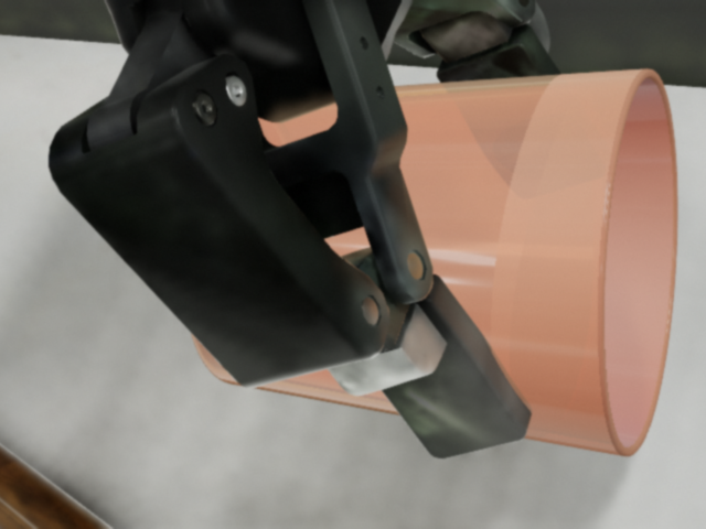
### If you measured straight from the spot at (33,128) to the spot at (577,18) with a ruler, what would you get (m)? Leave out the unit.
0.141

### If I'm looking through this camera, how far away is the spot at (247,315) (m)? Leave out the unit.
0.337

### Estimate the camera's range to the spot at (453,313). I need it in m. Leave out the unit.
0.368

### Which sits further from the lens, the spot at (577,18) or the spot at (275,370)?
spot at (577,18)

